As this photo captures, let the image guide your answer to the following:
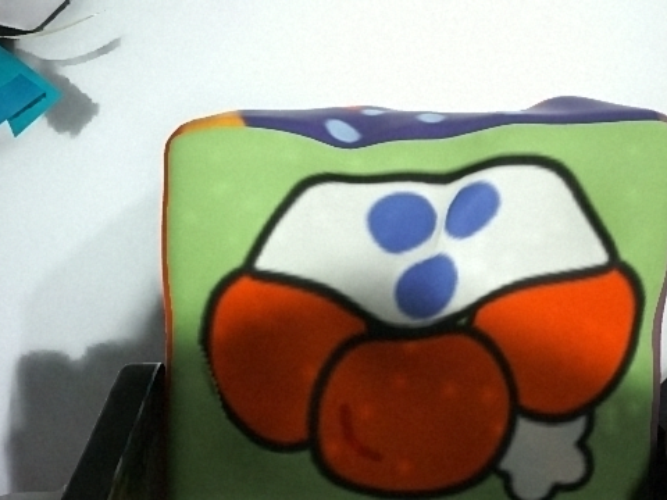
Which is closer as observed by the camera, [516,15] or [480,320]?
[480,320]

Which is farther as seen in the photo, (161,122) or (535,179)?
(161,122)

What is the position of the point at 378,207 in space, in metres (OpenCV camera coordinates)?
(0.007, -0.006, 0.112)

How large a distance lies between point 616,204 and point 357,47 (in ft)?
0.302

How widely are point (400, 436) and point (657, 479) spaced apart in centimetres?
50.3

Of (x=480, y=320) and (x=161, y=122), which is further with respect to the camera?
(x=161, y=122)

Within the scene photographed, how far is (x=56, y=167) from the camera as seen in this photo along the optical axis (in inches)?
7.46

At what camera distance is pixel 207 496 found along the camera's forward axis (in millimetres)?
117

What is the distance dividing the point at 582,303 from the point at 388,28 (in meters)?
0.098

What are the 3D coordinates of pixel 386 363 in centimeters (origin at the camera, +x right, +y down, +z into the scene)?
(0.8, 1.6, 11.0)

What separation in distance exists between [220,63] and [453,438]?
0.113 m

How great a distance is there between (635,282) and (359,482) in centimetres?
5.0

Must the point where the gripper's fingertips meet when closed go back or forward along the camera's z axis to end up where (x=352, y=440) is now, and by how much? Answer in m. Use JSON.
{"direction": "back", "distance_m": 0.030}

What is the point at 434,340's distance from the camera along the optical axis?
0.108 metres

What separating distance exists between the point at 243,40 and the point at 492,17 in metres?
0.060

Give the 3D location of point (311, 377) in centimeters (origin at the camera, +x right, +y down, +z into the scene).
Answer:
(-0.3, 1.8, 11.0)

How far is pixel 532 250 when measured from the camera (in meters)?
0.110

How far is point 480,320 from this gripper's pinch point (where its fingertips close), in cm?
3.4

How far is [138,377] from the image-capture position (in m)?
0.120

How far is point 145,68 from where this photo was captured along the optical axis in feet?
0.609

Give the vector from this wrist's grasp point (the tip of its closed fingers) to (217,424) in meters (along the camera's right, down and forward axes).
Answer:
(-0.033, 0.006, -0.027)

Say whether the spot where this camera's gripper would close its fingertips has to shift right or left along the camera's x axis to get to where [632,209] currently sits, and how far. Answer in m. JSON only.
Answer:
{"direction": "right", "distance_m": 0.028}

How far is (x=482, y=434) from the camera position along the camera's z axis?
111 mm

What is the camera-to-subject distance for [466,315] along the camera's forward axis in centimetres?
10.8

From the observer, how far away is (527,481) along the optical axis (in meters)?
0.111
